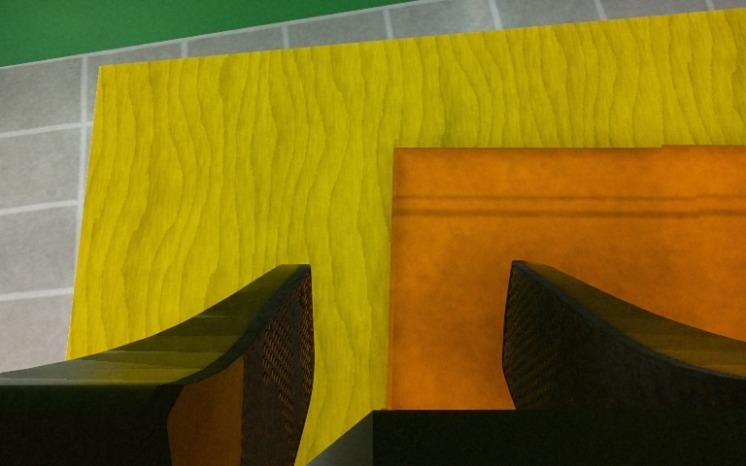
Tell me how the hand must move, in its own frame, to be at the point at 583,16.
Right 3.4 in, up 2.2 in, forward 7.1 in
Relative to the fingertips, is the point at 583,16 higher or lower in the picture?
Higher
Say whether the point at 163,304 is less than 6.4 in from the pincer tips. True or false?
True
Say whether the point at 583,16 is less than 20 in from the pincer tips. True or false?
True
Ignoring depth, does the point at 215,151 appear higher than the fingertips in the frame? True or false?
True
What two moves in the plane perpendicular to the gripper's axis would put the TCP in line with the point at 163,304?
Left 2.3 in, down 0.6 in
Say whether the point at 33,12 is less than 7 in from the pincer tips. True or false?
False
